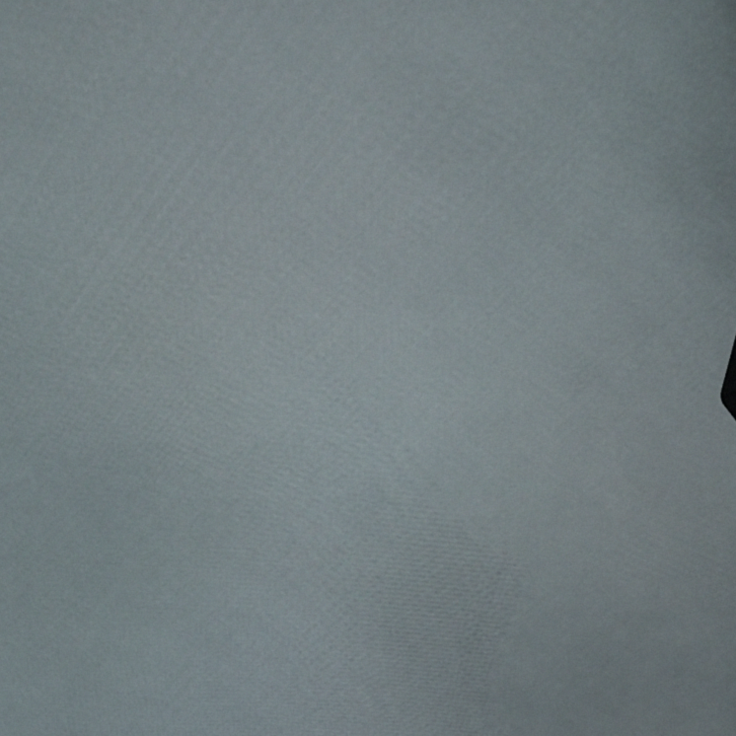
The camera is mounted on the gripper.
how far away is the surface at column 718, row 328 from the camera in this shot
A: 15.2 cm
B: 23.5 cm
C: 9.8 cm
D: 6.3 cm
B
Between the surface at column 236, row 26 and the surface at column 287, row 401, which is at greater depth?
A: the surface at column 236, row 26
B: the surface at column 287, row 401
B
Distance of the surface at column 482, row 135 from the lens?
A: 21.3 cm
B: 9.5 cm
C: 6.4 cm
D: 14.2 cm
A
Is the surface at column 445, row 130 nearer the camera than the surface at column 428, row 516, or is it the reverse?
A: the surface at column 428, row 516
B: the surface at column 445, row 130
B
What is the distance between the camera and the surface at column 473, row 675?
A: 28.8 cm
B: 54.6 cm
A
